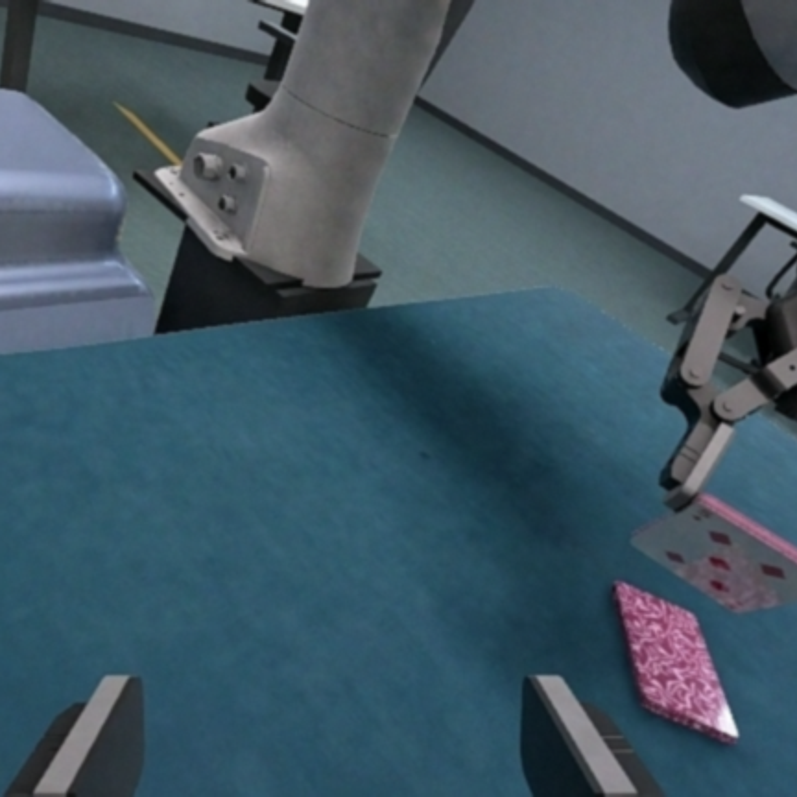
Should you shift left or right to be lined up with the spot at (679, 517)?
Right.
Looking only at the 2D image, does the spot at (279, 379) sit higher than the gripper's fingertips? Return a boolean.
True.
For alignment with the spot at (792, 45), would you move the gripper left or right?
Right.
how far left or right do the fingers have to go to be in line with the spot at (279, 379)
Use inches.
1.3 inches to the left.
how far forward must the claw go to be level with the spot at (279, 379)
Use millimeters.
344 millimeters.
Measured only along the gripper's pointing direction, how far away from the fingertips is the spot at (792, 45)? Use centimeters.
21.1 centimeters.
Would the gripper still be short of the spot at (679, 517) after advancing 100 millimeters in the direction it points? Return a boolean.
True
